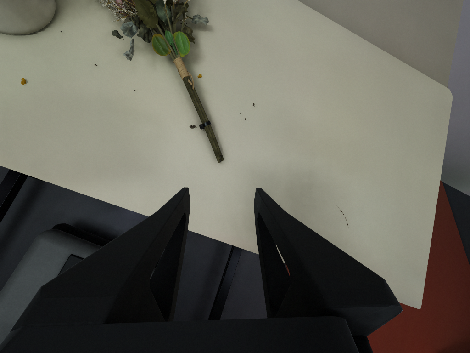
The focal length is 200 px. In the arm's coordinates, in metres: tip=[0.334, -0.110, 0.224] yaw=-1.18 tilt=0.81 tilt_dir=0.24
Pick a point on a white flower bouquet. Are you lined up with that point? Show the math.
White flower bouquet: pixel (175, 43)
Going straight down, the gripper lands at: (205, 200)
Offset right in the image ≈ -0.042 m
Offset up in the image ≈ 0.179 m
Image right, in the arm's axes = (cos(yaw), sin(yaw)) = (cos(-1.18), sin(-1.18)) = (0.381, -0.925)
Image up, in the arm's axes = (-sin(yaw), cos(yaw)) = (0.925, 0.381)
Move = offset right × image right + offset up × image up = -0.042 × (0.381, -0.925) + 0.179 × (0.925, 0.381) = (0.150, 0.107) m
Target = tip + move = (0.334, -0.110) + (0.150, 0.107) = (0.484, -0.003) m
Distance to move = √(0.150² + 0.107²) = 0.184 m
Lined up (within 0.02 m)? 0.184 ≥ 0.02, so no
